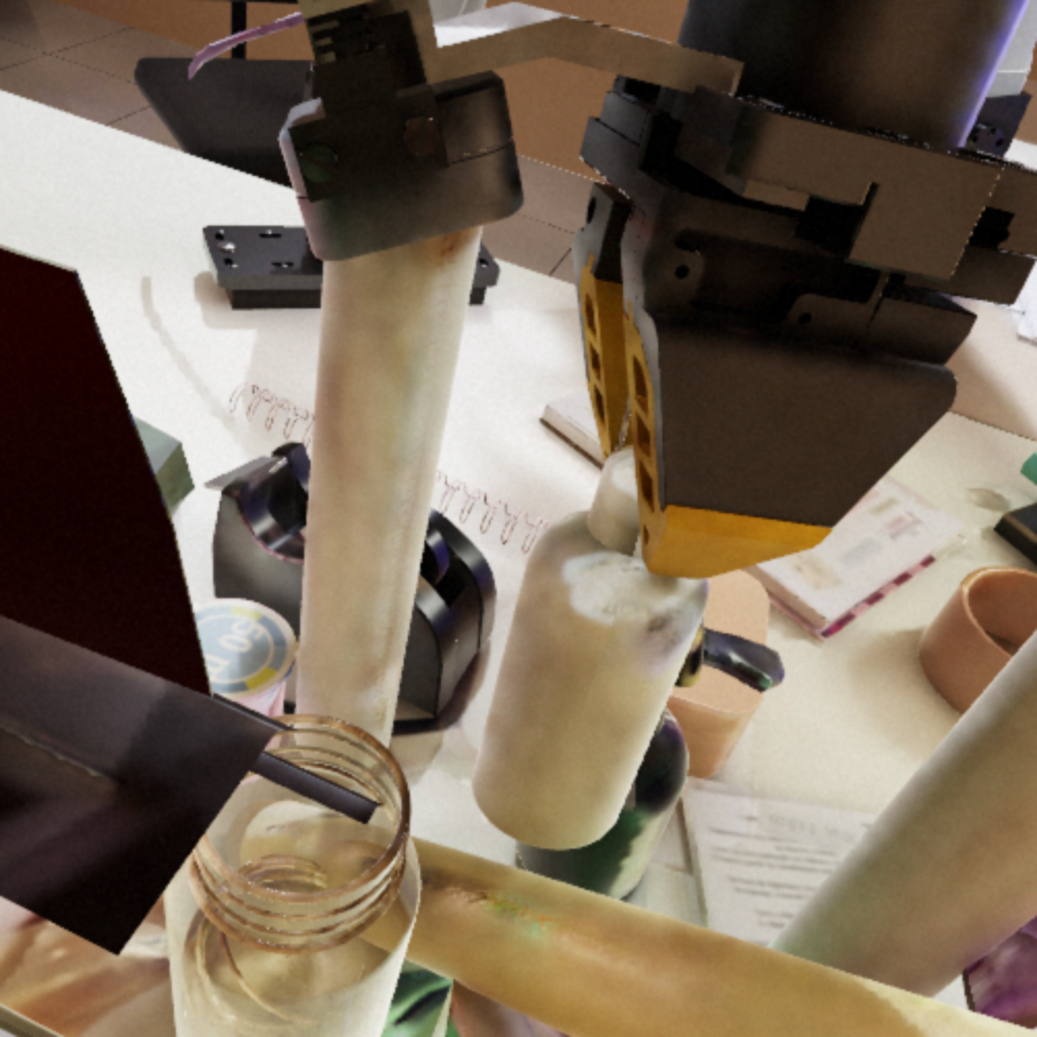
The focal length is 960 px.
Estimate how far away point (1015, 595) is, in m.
0.515
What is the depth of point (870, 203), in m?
0.146
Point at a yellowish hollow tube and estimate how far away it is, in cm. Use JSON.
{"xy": [675, 996], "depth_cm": 20.2}
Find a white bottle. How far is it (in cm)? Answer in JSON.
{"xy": [588, 733], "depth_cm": 24.0}
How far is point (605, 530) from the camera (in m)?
0.225
